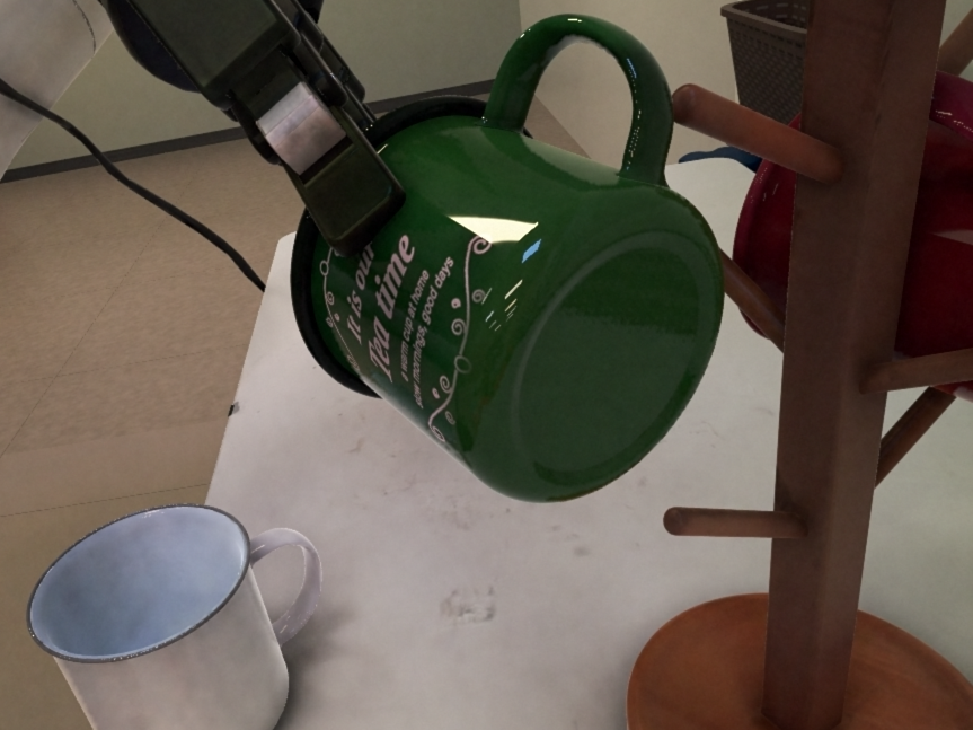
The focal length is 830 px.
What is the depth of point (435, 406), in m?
0.18
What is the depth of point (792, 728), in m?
0.34
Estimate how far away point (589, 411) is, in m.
0.19
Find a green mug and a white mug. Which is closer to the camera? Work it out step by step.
Green mug: at (585, 335), depth ≈ 17.9 cm
White mug: at (133, 639), depth ≈ 46.6 cm
Compare the depths: 17.9 < 46.6
Closer: green mug
